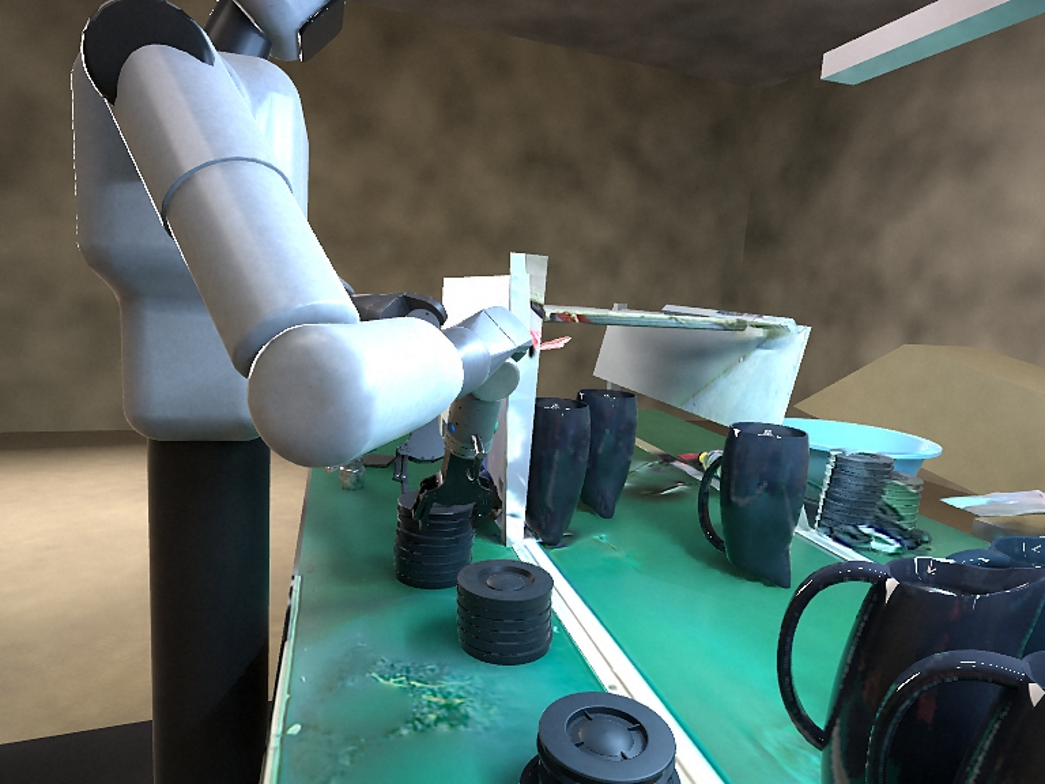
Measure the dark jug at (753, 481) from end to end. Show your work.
Physical size ≈ 23.1 cm
Endpoints: (740, 569), (762, 423)
Apparent size = sqrt((762 - 740)^2 + (569 - 423)^2) = 148 px
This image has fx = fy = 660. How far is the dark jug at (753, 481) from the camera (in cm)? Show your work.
Depth = focal length * physical size / apparent size = 660 * 23.1 / 148 = 103.0 cm
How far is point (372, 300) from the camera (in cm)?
109.4
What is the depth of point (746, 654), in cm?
79.6
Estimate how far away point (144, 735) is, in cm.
159.3
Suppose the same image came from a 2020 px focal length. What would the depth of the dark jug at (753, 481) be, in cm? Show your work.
Depth = focal length * physical size / apparent size = 2020 * 23.1 / 148 = 315.3 cm
